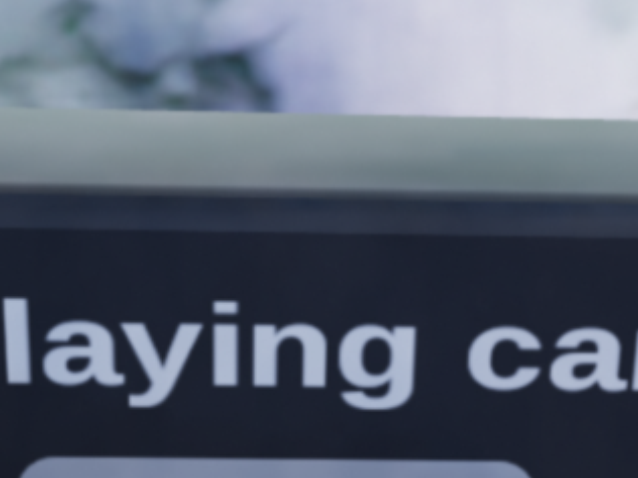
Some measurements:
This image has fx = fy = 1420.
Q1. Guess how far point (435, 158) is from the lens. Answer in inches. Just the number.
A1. 3

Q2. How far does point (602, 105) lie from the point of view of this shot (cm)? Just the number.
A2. 15

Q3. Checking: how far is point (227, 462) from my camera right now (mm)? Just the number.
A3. 75

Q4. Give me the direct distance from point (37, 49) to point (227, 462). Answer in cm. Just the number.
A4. 8

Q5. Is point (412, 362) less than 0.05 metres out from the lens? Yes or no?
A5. No

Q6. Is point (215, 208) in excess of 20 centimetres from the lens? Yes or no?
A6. No

